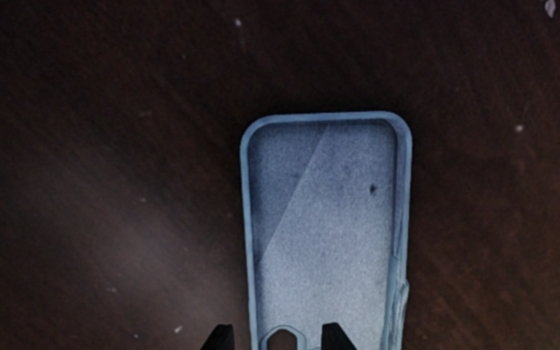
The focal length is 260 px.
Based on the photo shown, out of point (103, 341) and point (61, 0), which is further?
point (103, 341)

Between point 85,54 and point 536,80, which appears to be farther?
point 536,80

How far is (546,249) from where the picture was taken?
14.7 cm

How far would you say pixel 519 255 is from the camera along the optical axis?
147 mm

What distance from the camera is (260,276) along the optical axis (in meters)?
0.128

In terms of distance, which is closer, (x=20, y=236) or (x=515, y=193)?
(x=20, y=236)

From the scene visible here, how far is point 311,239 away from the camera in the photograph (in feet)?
0.419

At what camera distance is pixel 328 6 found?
0.112 m

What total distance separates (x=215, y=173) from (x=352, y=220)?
70mm

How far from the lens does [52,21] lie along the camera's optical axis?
10.2 centimetres

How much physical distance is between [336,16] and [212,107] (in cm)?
6.8

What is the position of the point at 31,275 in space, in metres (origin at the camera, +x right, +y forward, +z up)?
(-0.121, 0.123, -0.049)

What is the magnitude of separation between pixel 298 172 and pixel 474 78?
9.4cm

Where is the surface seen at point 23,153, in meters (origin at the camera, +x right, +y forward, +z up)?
(-0.114, 0.111, 0.010)

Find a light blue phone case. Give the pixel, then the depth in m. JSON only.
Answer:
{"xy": [310, 211], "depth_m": 0.125}

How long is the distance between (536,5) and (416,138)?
3.10 inches

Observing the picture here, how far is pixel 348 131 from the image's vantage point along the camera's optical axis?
12.0cm

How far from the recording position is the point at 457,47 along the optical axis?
4.75 inches
